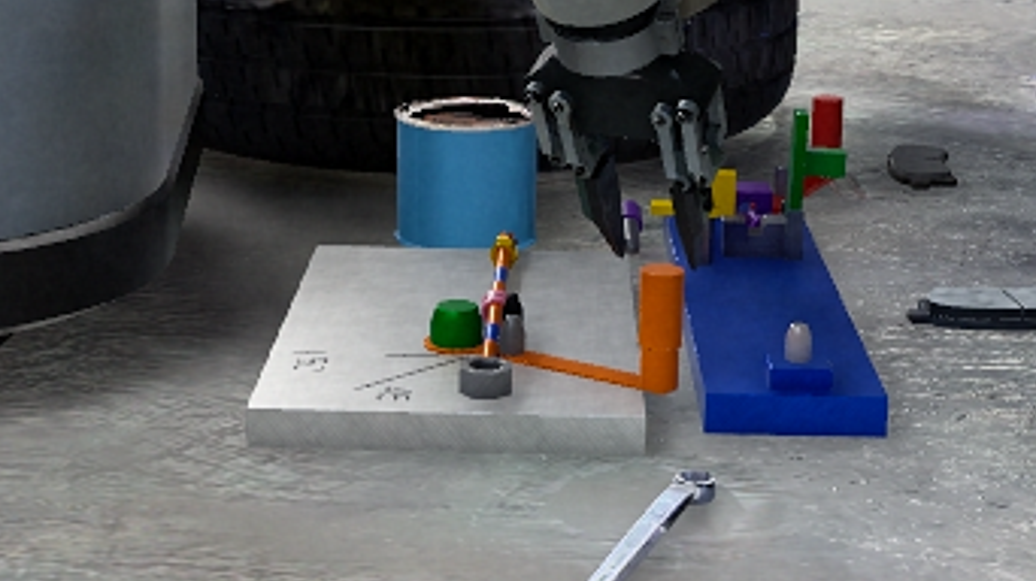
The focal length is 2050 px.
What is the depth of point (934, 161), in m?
1.63
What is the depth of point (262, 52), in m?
1.56
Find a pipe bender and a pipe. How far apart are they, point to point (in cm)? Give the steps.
Pipe bender: at (571, 394), depth: about 105.2 cm
Pipe: at (480, 370), depth: about 104.4 cm
Offset across the image: about 4.8 cm
Depth offset = 105.2 - 104.4 = 0.8 cm
Distance = sqrt(offset across the image^2 + depth offset^2) = sqrt(4.8^2 + 0.8^2) = 4.9 cm
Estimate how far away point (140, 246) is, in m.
1.10
